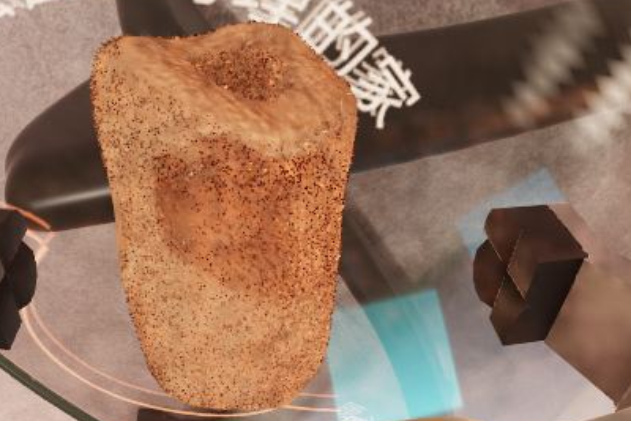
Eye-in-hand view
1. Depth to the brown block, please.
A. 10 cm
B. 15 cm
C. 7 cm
B
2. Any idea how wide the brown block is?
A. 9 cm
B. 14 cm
A
